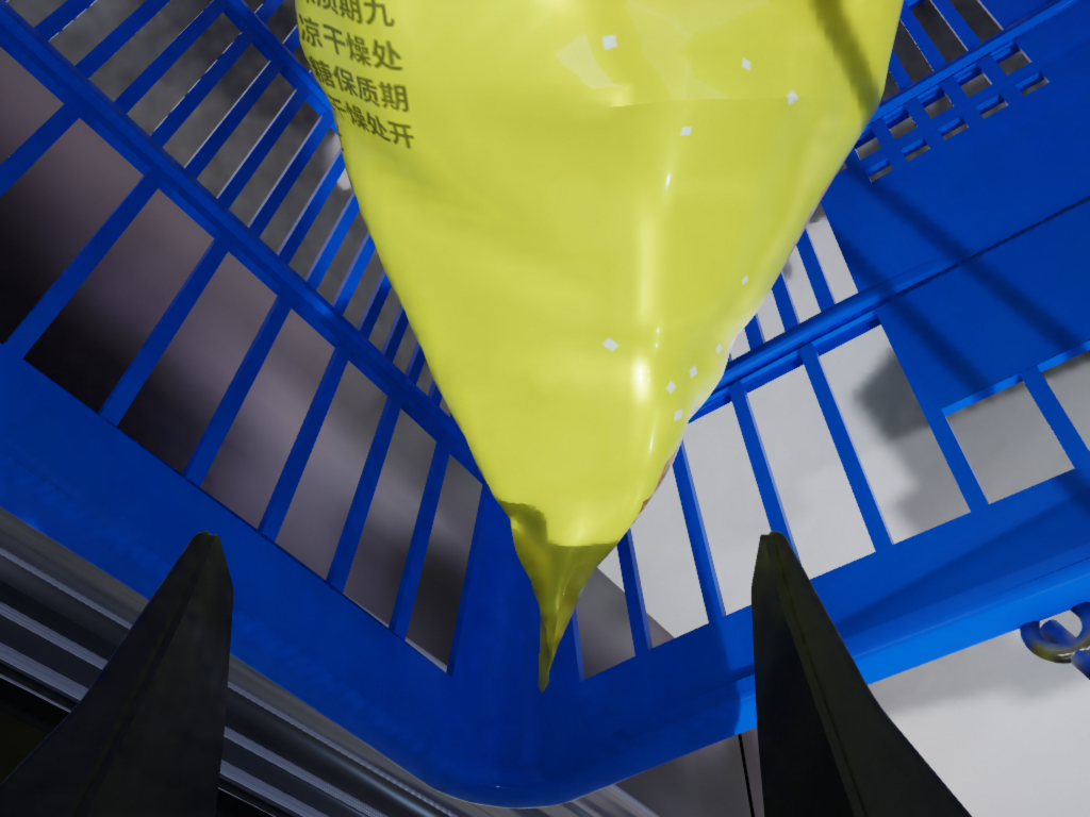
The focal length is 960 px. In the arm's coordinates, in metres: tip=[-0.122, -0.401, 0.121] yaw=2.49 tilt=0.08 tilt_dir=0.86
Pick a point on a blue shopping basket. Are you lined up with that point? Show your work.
Blue shopping basket: pixel (572, 753)
Where the gripper would land: (499, 417)
Gap right in the picture ≈ 0.013 m
Gap up in the picture ≈ -0.098 m
Picture right, in the arm's axes = (cos(yaw), sin(yaw)) = (cos(2.49), sin(2.49)) = (-0.795, 0.606)
Picture up, in the arm's axes = (-sin(yaw), cos(yaw)) = (-0.606, -0.795)
Move = gap right × picture right + gap up × picture up = 0.013 × (-0.795, 0.606) + (-0.098) × (-0.606, -0.795) = (0.049, 0.086) m
New position = tip + move = (-0.122, -0.401) + (0.049, 0.086) = (-0.073, -0.315) m
Length of the move = √(0.049² + 0.086²) = 0.099 m
Lined up (within 0.02 m)? 0.099 ≥ 0.02, so no
